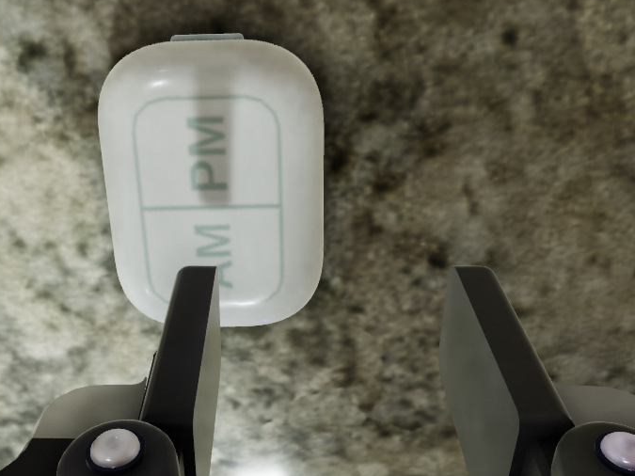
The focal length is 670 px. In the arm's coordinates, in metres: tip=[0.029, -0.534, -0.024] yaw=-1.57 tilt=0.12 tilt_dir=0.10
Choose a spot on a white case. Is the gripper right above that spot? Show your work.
White case: pixel (246, 173)
Going straight down, the gripper lands at: (323, 246)
Offset right in the image ≈ -0.015 m
Offset up in the image ≈ 0.018 m
Image right, in the arm's axes = (cos(yaw), sin(yaw)) = (cos(-1.57), sin(-1.57)) = (0.001, -1.000)
Image up, in the arm's axes = (-sin(yaw), cos(yaw)) = (1.000, 0.001)
Move = offset right × image right + offset up × image up = -0.015 × (0.001, -1.000) + 0.018 × (1.000, 0.001) = (0.018, 0.015) m
New position = tip + move = (0.029, -0.534) + (0.018, 0.015) = (0.047, -0.519) m
Length of the move = √(0.018² + 0.015²) = 0.023 m
Lined up (within 0.02 m)? 0.023 ≥ 0.02, so no
